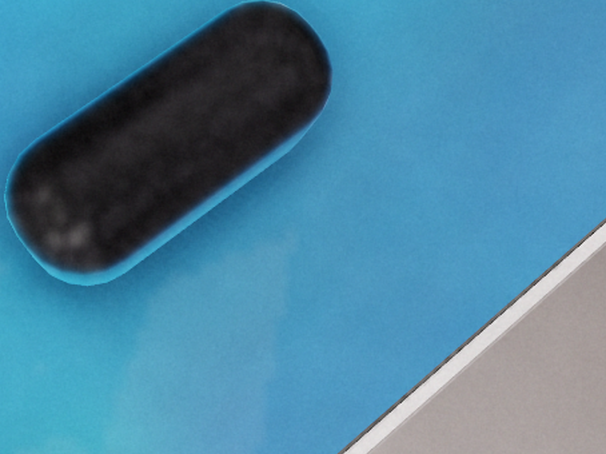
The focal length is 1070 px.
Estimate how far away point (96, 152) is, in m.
0.147
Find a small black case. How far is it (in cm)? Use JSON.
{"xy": [164, 124], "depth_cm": 14.9}
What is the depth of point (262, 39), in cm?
15.4
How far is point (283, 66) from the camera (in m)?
0.154
